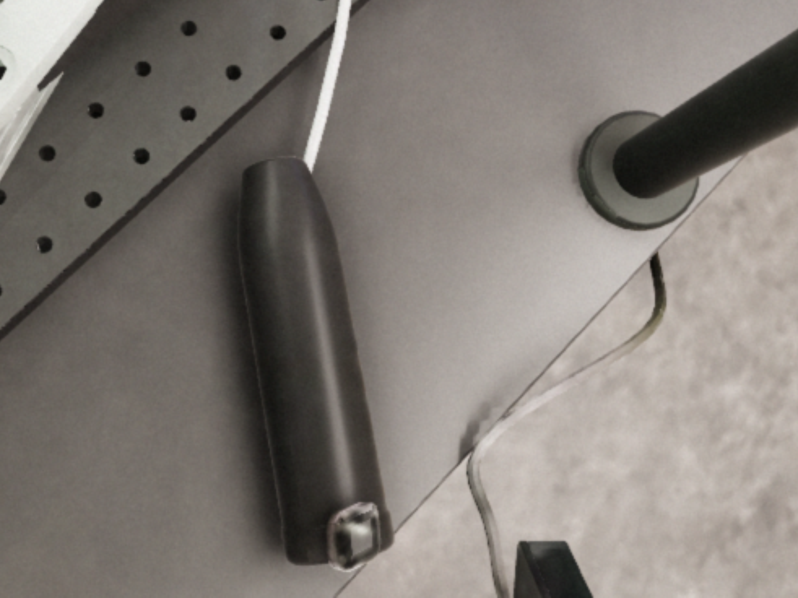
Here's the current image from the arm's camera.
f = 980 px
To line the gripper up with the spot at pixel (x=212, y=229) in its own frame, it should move 0.018 m left and 0.015 m down.
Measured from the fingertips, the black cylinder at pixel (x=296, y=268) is 0.207 m away.
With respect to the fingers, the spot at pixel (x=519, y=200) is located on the right.
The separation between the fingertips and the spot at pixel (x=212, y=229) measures 0.249 m.
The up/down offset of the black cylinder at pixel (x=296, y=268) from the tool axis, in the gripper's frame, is 0.018 m down.
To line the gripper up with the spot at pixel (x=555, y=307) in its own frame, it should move 0.123 m right and 0.049 m down.
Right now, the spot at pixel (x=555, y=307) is 0.281 m from the gripper tips.
